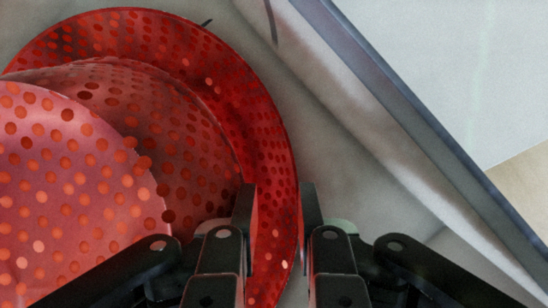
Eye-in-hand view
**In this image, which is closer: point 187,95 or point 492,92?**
point 187,95

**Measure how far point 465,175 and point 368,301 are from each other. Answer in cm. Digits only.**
3.7

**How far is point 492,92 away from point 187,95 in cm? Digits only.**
16.4

